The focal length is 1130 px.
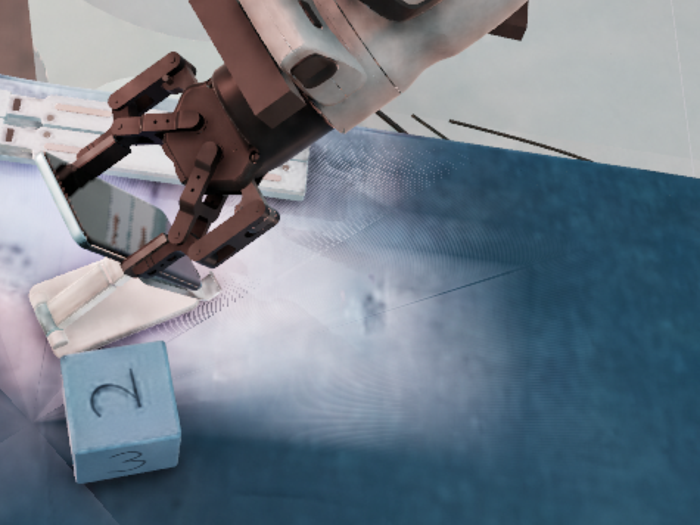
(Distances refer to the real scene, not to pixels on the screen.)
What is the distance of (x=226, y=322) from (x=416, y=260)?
0.167 m

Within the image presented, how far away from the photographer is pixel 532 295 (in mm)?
931

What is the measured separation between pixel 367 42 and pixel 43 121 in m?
0.347

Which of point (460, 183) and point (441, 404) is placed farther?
point (460, 183)

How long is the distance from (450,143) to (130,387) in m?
0.378

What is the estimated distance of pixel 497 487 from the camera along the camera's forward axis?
33.31 inches

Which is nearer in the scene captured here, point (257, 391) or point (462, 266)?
point (257, 391)

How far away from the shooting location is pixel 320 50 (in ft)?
2.124

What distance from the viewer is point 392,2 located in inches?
25.12

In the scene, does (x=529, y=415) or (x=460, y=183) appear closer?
(x=529, y=415)

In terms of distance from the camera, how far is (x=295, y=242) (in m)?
0.915

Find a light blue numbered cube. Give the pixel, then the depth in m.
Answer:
[133,438], 0.746 m

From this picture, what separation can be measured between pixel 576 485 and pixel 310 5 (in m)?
0.420

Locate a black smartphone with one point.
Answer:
[118,233]

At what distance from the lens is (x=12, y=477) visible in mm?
788

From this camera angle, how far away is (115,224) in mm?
746

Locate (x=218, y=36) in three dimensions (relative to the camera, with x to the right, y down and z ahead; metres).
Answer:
(-0.077, -0.133, 0.663)

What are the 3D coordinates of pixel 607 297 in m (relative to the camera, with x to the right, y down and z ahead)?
(0.216, 0.029, 0.943)

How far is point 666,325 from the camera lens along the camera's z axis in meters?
0.941
